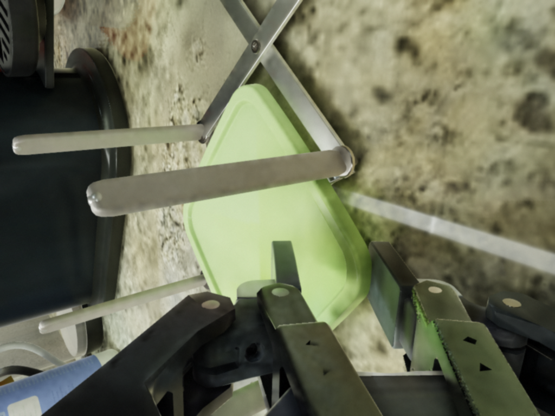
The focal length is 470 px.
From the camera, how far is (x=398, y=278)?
141mm

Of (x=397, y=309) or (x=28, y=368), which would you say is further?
(x=28, y=368)

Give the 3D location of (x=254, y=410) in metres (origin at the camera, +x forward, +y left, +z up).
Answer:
(0.173, 0.008, -0.074)

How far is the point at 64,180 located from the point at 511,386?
0.339 meters

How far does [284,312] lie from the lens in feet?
0.379

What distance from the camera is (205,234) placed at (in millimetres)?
258

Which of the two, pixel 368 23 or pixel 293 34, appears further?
pixel 293 34

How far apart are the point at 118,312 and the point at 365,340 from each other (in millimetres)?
328

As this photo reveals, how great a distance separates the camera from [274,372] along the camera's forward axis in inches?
4.21

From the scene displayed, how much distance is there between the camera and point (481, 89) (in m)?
0.136

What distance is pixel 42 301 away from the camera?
42.0 cm

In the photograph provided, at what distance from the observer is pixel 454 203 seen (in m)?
0.149

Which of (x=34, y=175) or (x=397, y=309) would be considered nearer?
(x=397, y=309)

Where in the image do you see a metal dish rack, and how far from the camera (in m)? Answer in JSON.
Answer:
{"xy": [237, 182], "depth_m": 0.145}

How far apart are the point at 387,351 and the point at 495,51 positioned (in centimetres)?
11.3

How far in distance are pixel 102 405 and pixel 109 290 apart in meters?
0.376

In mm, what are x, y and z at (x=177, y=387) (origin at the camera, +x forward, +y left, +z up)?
(101, 21, -38)

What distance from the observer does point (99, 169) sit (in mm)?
365
